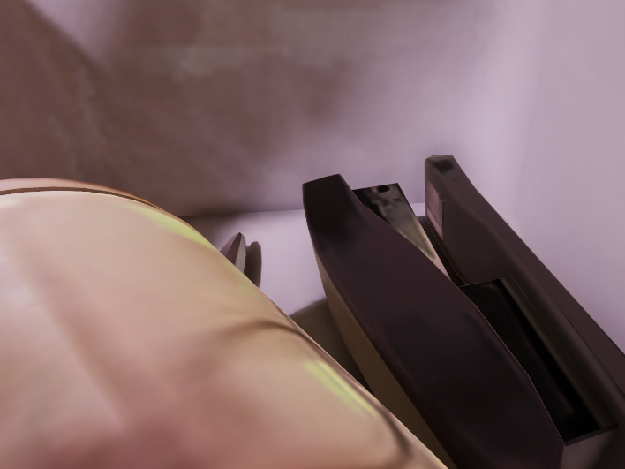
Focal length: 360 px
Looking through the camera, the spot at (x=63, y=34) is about 137 millimetres away.
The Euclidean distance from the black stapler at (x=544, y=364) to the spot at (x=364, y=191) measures 77 millimetres.
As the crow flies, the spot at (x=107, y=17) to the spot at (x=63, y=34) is 16 millimetres.
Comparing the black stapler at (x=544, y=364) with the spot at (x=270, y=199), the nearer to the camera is the black stapler at (x=544, y=364).
